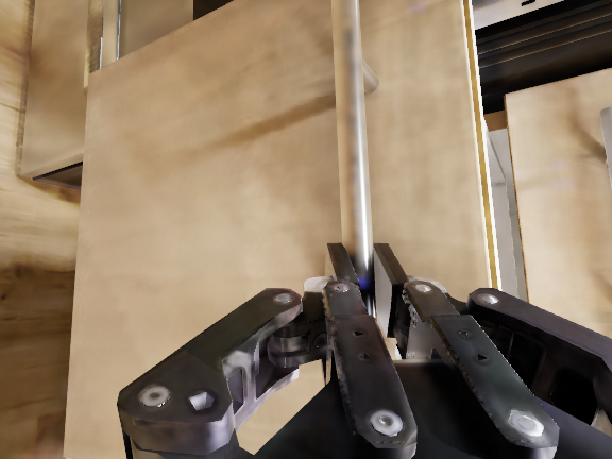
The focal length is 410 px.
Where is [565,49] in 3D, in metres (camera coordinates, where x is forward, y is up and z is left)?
(0.351, 0.152, -0.219)

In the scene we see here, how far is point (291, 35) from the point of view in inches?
9.22

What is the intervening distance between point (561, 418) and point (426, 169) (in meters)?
0.118

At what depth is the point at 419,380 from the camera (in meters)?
0.094

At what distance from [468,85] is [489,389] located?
0.460 feet

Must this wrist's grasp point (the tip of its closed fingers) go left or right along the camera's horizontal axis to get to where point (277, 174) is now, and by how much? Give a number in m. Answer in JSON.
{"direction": "left", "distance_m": 0.037}

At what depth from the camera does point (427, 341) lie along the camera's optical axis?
4.27 inches

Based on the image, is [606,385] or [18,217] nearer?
[606,385]

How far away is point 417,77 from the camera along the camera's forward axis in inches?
7.58

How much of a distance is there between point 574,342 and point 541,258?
0.299 m

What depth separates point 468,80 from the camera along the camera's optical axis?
0.181 m

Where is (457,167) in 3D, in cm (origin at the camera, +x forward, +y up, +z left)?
(17.8, 2.7, -6.5)

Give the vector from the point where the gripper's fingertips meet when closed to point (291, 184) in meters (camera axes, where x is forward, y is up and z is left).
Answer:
(0.046, 0.040, 0.029)

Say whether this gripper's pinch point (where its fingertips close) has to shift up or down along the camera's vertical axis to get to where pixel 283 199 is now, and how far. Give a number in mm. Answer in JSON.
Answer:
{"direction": "up", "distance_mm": 32}

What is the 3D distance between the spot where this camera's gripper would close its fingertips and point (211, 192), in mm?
115

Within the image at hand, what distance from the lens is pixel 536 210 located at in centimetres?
37.6

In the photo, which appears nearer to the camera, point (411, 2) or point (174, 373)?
point (174, 373)

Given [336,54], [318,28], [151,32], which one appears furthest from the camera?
[151,32]

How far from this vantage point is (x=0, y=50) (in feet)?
2.132

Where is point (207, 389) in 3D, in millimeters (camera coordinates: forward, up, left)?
(85, -34, 21)

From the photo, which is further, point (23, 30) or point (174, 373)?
point (23, 30)

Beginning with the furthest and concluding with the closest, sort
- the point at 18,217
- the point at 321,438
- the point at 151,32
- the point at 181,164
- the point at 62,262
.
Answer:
the point at 62,262, the point at 18,217, the point at 151,32, the point at 181,164, the point at 321,438

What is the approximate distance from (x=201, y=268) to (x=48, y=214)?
1.914 feet

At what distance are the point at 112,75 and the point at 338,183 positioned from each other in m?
0.230

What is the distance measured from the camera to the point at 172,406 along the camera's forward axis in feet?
0.265

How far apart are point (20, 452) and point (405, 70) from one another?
0.766m

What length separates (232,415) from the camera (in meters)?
0.083
